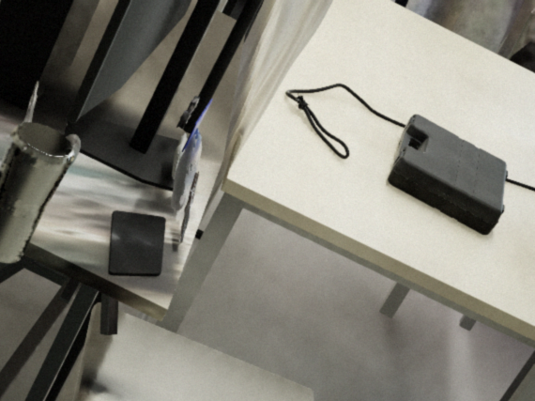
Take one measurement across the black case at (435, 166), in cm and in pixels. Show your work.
Real size ≈ 22.2 cm
Edge pixels: (398, 146), (502, 203)
Size in the image = √((502 - 398)² + (203 - 146)²) = 119 px
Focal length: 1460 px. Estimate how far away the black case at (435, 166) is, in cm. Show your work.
Depth = focal length × real size / size in the image = 1460 × 22.2 / 119 = 272.4 cm
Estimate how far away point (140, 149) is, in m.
2.294
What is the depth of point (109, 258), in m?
1.998
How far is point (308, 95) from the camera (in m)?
2.856
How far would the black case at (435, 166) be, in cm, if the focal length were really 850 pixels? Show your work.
Depth = focal length × real size / size in the image = 850 × 22.2 / 119 = 158.6 cm
